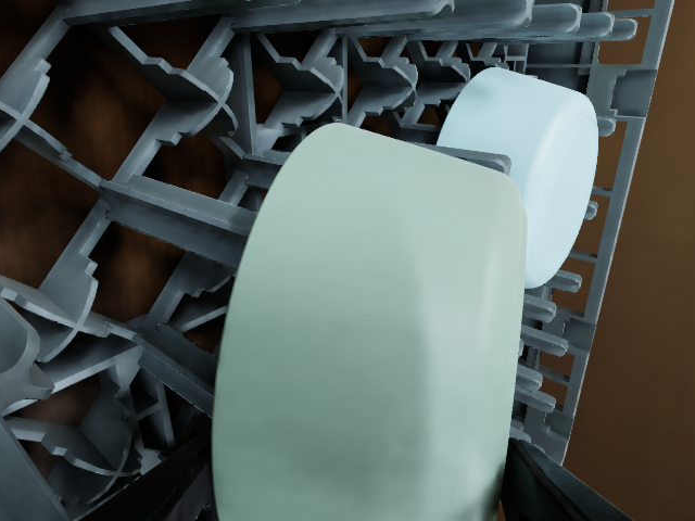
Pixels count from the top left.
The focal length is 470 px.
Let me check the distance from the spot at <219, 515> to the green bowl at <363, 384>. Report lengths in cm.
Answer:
~3.7 cm.
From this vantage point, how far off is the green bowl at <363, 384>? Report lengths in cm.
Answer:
~7.7 cm.
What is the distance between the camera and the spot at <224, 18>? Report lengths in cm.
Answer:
~15.9 cm.
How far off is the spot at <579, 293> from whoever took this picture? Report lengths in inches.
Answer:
~17.8 in.
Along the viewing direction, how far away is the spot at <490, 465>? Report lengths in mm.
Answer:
~79 mm.
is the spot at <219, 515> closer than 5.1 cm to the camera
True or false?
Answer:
False.
